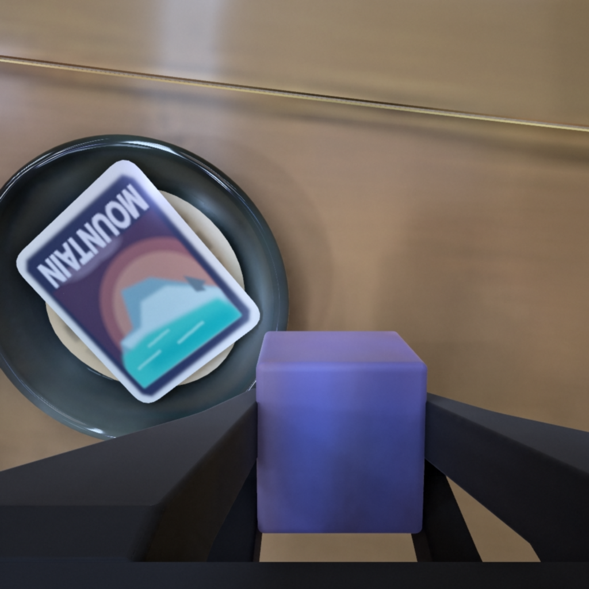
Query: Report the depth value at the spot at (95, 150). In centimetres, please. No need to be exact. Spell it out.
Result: Fifteen centimetres
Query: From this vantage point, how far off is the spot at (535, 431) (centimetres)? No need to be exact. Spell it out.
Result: Six centimetres
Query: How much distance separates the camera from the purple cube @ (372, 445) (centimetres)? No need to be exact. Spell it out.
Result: Nine centimetres
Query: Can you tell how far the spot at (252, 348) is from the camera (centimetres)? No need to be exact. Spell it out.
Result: Seventeen centimetres
